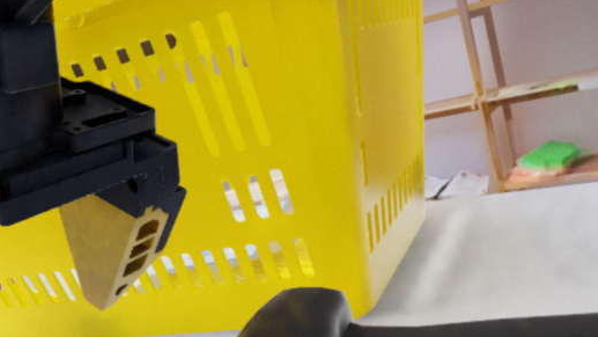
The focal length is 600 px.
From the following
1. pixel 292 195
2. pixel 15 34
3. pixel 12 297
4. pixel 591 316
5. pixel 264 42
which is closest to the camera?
pixel 15 34

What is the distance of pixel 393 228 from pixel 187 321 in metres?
0.15

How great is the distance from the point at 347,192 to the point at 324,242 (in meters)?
0.03

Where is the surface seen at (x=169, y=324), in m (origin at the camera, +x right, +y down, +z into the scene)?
(-0.088, 0.106, 0.411)

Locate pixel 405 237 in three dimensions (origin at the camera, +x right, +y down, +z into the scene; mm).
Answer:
(79, 51, 444)

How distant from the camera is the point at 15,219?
18.4 cm

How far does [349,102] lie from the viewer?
321 millimetres

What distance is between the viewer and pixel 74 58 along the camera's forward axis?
1.110ft

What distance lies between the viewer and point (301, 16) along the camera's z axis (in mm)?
288

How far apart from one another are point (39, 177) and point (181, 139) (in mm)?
153

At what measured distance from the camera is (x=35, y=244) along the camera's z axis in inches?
16.51

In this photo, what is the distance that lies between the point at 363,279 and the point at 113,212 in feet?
0.55

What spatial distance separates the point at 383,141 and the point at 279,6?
131 mm

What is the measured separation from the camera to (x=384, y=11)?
0.39 m

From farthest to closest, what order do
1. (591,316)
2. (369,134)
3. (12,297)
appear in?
1. (12,297)
2. (369,134)
3. (591,316)

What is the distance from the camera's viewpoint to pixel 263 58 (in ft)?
0.99

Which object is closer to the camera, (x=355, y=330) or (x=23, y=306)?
(x=355, y=330)

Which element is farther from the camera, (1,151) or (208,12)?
(208,12)

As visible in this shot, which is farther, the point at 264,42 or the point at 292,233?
the point at 292,233

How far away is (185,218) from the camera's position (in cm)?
36.4

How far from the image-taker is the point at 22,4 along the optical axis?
0.17 metres

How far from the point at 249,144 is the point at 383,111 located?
10.2 centimetres

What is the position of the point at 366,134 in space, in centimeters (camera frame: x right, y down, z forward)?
(3.9, -1.9, 34.9)
